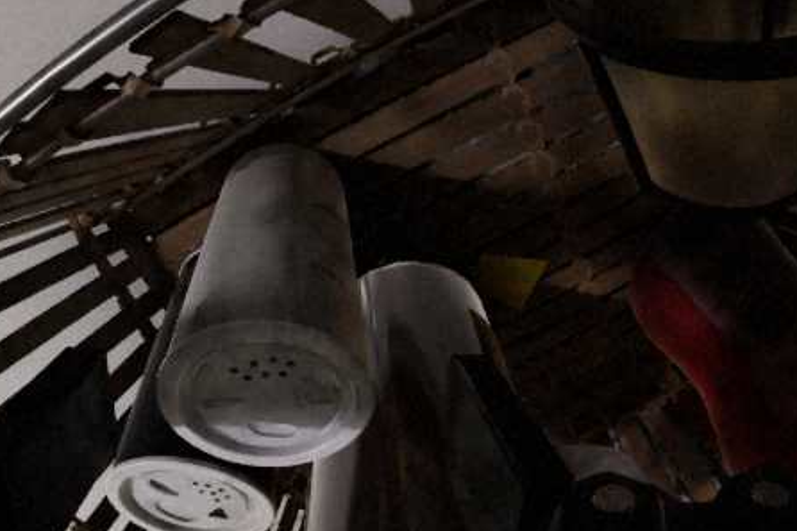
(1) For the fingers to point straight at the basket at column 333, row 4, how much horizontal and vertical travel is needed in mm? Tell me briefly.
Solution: 10 millimeters to the right and 70 millimeters up, roughly.
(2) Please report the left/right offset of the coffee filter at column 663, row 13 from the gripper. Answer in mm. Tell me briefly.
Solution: 120 millimeters to the right or so.
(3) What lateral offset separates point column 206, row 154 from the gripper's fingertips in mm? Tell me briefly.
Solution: Best guess: 27 millimeters to the left.
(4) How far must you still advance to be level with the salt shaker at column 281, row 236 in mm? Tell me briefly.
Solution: Roughly 23 millimeters.
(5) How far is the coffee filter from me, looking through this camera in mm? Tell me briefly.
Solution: Depth: 142 millimeters.
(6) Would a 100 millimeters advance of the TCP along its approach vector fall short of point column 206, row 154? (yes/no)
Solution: No
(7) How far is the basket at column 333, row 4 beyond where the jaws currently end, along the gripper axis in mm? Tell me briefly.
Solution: 12 millimeters from the fingertips.
